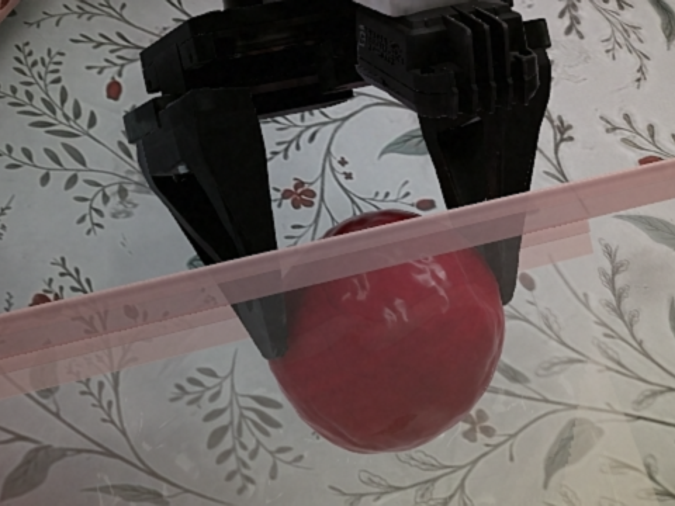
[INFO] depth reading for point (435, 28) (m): 0.545
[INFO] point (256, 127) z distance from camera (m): 0.598
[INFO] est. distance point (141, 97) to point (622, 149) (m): 0.196
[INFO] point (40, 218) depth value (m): 0.778
